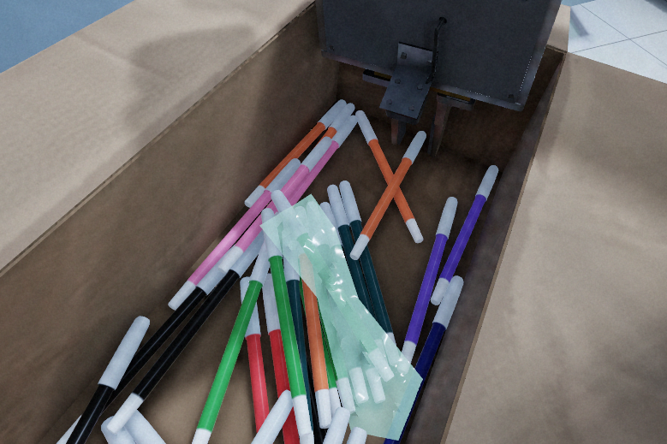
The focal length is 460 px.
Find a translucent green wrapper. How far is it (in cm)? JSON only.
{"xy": [390, 382], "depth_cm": 26.3}
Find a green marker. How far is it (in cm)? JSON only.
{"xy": [274, 266], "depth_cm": 29.7}
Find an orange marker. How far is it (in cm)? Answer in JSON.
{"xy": [372, 221], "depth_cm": 33.9}
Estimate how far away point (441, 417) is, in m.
0.18
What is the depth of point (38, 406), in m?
0.23
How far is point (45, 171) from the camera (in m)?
0.21
